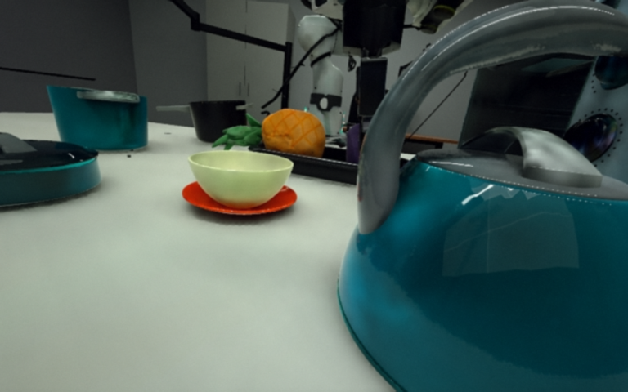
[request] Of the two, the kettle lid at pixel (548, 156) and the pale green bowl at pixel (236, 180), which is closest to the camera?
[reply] The kettle lid.
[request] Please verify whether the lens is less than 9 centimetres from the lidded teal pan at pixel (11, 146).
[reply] No.
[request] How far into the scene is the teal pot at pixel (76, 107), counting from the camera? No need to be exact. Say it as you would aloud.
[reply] Thirty-four centimetres.
